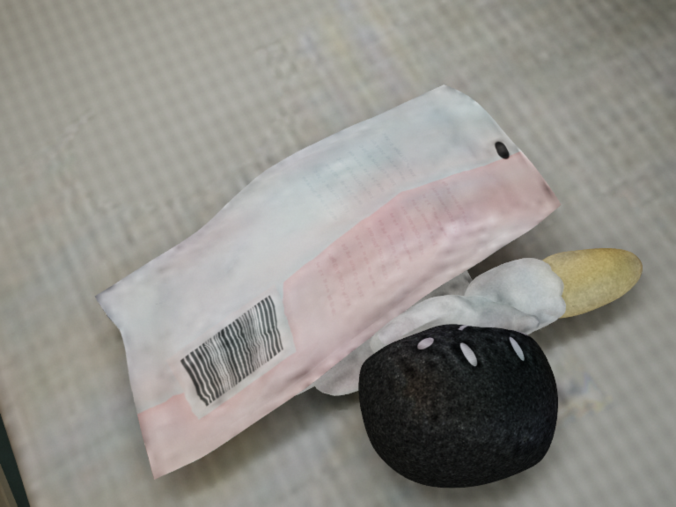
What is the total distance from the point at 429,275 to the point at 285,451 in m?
0.104

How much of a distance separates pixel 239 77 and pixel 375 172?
12.6 cm

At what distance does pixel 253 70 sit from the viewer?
562 mm

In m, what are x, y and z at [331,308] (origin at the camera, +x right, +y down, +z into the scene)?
(-0.003, 0.023, 0.443)

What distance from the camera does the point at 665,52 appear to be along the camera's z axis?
1.785ft

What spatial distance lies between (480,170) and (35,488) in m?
0.246

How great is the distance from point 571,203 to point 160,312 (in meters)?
0.204

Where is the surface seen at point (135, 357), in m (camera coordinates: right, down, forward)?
(-0.088, 0.045, 0.459)

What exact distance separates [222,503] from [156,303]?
3.66 inches

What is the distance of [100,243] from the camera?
52.6 cm

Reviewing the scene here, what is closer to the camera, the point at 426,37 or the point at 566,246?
the point at 566,246

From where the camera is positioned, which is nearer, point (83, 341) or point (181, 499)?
point (181, 499)

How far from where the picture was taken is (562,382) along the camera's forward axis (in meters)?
0.474

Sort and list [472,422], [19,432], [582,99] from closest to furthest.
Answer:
[472,422], [19,432], [582,99]

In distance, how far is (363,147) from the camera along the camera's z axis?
484 millimetres

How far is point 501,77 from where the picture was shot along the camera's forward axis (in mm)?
546

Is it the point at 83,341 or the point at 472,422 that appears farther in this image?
the point at 83,341

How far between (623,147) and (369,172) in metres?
0.138

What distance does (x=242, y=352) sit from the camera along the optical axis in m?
0.446

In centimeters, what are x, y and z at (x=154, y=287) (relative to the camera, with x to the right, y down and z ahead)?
(-8.2, 1.5, 47.1)

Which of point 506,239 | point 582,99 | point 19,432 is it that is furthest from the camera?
point 582,99

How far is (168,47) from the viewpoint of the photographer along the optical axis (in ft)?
1.882

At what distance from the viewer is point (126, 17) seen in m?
0.585
